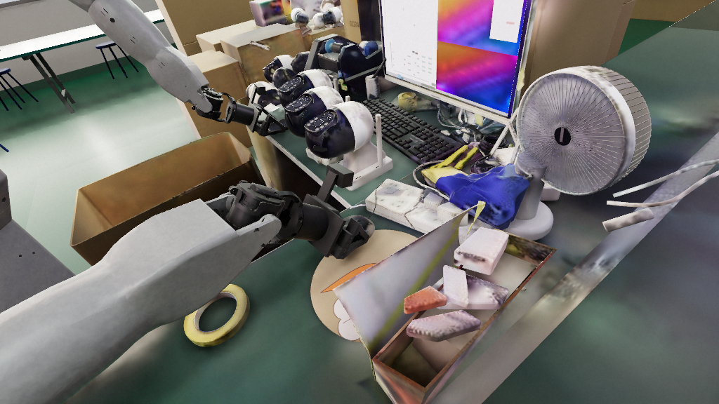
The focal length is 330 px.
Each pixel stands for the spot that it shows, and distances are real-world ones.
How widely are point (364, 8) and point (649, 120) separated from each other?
1.091 metres

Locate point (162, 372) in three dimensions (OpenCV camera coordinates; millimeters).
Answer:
(-293, 255, 489)

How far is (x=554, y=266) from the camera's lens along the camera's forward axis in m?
0.531

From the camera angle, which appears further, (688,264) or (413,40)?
(413,40)

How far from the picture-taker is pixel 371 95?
3.594 feet

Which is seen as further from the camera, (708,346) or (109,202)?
(109,202)

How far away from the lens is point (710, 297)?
0.461 metres

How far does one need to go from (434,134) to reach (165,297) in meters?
0.718

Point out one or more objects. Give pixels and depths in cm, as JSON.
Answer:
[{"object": "white desk fan", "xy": [609, 125], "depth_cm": 38.8}, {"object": "open box", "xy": [412, 376], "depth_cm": 43.2}, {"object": "blue cloth", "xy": [510, 187], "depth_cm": 51.1}, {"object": "yellow tape roll", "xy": [239, 313], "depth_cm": 53.2}, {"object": "pinkish-white flat block", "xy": [440, 328], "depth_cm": 35.4}]

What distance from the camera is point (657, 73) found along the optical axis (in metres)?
0.988

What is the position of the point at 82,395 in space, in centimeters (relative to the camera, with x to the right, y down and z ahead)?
(-40.5, 28.4, 48.0)

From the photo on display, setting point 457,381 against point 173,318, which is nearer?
point 173,318

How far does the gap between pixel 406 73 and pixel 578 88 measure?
61.7 centimetres

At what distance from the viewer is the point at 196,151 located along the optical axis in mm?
1380

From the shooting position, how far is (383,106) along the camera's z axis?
1.040 meters

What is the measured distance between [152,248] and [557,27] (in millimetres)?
1026

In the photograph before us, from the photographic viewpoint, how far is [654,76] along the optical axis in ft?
3.204

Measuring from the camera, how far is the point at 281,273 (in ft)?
1.980
